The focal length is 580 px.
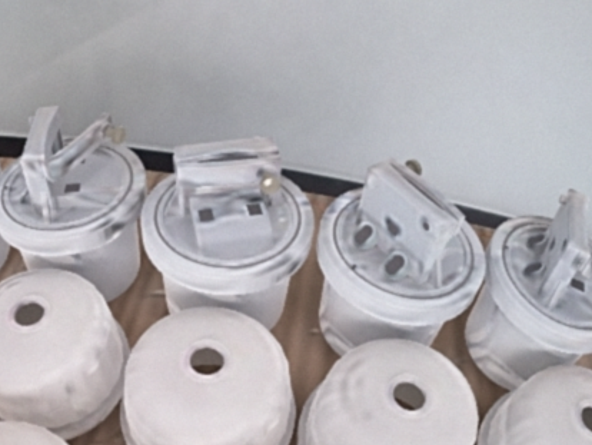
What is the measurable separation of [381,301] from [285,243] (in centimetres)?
3.0

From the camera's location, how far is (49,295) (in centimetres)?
14.6

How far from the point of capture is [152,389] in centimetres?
13.2

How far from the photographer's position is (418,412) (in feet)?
0.43

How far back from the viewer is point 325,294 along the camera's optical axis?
0.18m

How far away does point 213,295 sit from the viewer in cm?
16.0

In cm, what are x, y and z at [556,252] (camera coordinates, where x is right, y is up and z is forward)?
(7.3, -0.6, 15.4)

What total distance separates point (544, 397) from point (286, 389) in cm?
7.0

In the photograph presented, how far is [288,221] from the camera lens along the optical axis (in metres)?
0.17

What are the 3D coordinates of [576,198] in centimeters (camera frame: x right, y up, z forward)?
(8.3, 1.0, 16.1)

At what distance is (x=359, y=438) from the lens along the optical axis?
0.13 metres

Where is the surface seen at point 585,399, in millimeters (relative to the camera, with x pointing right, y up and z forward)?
(80, -44, 141)

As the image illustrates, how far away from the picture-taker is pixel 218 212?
0.529 feet

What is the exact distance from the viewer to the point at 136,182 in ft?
0.57
